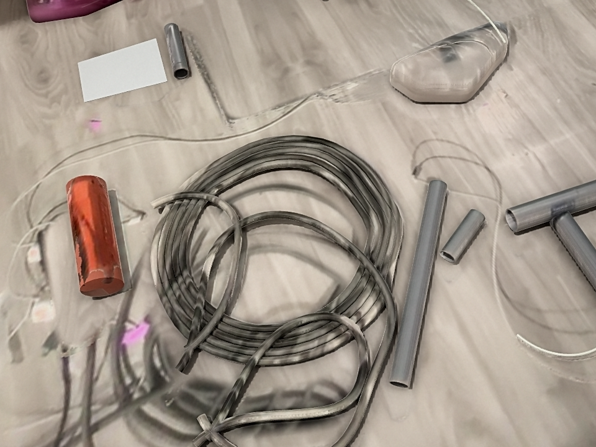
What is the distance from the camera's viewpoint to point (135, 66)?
999 mm

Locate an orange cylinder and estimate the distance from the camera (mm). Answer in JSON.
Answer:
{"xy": [96, 252], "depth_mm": 778}

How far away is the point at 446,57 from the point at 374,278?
35.7cm

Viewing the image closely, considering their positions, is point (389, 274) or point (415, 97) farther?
point (415, 97)

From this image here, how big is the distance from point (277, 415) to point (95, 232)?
34.4 cm

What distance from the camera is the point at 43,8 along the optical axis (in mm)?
1064

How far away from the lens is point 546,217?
76.2 cm

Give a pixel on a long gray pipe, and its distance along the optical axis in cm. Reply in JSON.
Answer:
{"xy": [405, 330], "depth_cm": 71.6}

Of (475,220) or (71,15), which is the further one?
(71,15)

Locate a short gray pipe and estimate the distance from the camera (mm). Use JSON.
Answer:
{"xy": [477, 216], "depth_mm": 776}

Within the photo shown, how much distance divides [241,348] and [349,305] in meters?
0.148

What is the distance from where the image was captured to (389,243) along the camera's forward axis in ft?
2.579

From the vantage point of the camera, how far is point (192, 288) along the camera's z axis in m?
0.784

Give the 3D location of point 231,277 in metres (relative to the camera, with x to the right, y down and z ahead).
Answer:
(-0.087, 0.072, 0.774)

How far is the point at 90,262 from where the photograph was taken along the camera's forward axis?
771 millimetres

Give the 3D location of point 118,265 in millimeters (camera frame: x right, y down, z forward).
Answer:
(-242, 57, 793)

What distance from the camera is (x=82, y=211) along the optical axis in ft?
2.649

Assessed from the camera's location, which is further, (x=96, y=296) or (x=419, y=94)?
(x=419, y=94)

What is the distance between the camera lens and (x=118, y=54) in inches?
40.00

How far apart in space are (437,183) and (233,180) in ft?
0.956
